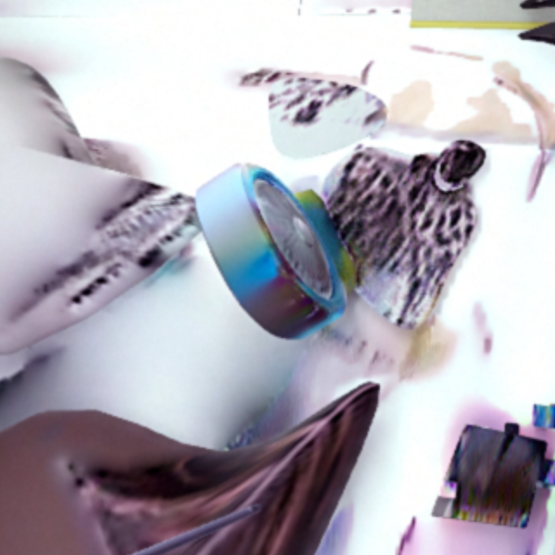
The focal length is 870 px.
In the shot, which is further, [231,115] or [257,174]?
[231,115]

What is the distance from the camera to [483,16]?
136.3 centimetres

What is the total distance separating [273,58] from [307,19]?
87 millimetres

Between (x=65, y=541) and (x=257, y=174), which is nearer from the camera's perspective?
(x=65, y=541)

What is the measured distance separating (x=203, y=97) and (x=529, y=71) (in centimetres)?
52.8

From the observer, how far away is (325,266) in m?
1.27

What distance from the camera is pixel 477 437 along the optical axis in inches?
48.50

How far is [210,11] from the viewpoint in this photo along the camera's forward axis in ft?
4.89

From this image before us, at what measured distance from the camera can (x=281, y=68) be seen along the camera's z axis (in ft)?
4.72

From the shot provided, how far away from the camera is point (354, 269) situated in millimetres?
1333

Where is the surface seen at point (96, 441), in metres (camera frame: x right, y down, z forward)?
(-0.264, 0.238, 1.279)

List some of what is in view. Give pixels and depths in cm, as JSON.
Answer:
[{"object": "blue desk fan", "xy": [302, 290], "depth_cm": 114.9}]

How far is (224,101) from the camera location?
145.2cm

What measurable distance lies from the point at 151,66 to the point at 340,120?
1.169ft

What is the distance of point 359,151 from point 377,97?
0.10 m

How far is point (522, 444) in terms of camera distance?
1.22 meters

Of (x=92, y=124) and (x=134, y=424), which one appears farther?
(x=92, y=124)

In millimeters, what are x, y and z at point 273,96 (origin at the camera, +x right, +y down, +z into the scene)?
(-7, -301, 1430)
